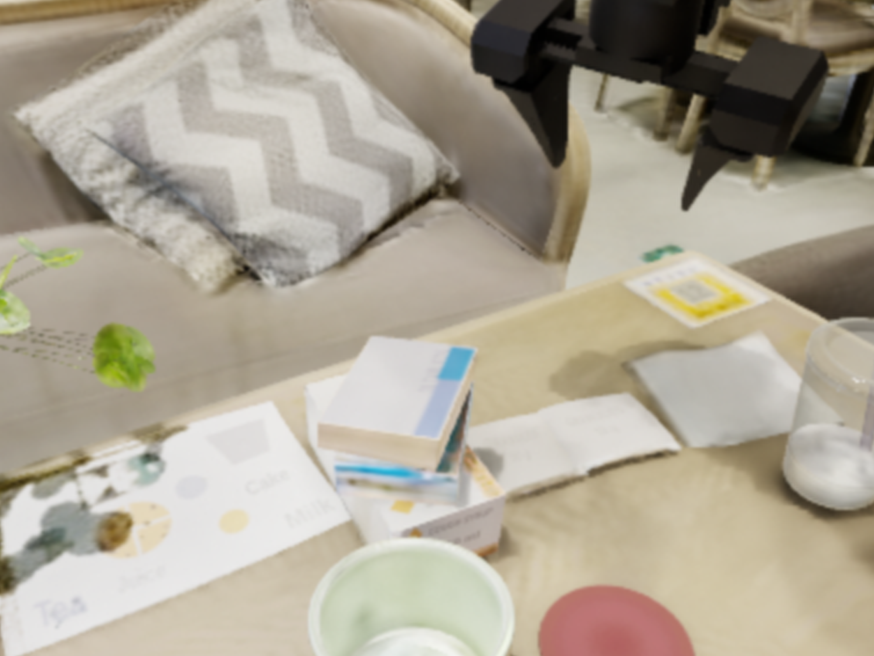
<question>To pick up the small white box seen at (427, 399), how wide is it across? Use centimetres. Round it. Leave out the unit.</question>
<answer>8</answer>
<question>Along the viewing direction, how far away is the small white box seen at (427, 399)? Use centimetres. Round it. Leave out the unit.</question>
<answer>47</answer>
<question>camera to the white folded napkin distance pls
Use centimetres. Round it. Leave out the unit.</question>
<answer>62</answer>
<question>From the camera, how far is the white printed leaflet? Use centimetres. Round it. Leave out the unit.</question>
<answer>55</answer>
